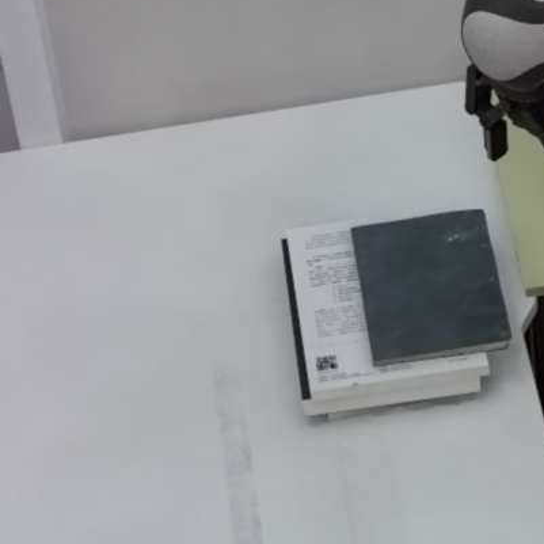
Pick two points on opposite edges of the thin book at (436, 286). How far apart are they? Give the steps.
Actual size ≈ 14.4 cm
Edge pixels: (362, 299), (498, 276)
Apparent size = √((498 - 362)² + (299 - 276)²) = 138 px
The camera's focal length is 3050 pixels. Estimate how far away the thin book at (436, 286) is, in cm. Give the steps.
Depth = focal length × actual size / apparent size = 3050 × 14.4 / 138 = 318.3 cm
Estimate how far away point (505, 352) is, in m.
3.18
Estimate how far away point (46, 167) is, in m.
3.48
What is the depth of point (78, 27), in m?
3.43
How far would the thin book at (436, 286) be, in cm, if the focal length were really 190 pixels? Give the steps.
Depth = focal length × actual size / apparent size = 190 × 14.4 / 138 = 19.8 cm
